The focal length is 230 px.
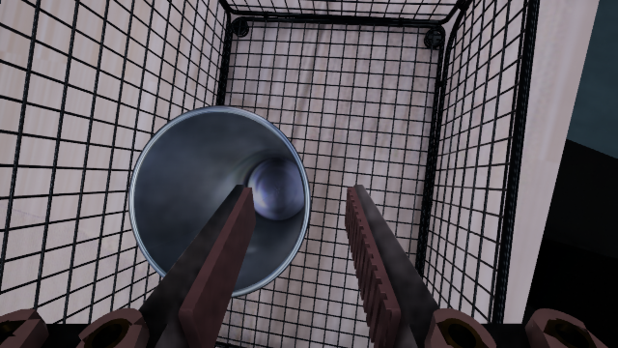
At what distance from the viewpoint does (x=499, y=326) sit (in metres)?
0.044

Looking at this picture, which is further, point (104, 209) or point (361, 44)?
point (361, 44)

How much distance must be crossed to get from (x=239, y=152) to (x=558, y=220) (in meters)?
0.680

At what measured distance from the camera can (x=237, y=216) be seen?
0.261 feet

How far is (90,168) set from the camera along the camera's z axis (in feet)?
0.388

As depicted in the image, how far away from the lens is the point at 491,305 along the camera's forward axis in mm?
112

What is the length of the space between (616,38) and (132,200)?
1370 millimetres

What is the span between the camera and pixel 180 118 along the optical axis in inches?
4.09

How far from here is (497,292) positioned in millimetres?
103

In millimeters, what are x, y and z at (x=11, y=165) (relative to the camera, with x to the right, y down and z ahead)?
(-116, -3, 89)

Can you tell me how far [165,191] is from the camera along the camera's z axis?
124mm

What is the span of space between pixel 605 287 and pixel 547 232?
0.153 m

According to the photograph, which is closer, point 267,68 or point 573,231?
point 267,68

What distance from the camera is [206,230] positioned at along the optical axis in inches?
2.81

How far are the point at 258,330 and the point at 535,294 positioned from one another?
54.1cm

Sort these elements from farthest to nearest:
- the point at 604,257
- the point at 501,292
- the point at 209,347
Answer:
the point at 604,257 → the point at 501,292 → the point at 209,347

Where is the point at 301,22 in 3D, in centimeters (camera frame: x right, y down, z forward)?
(-0.7, -14.2, 21.6)
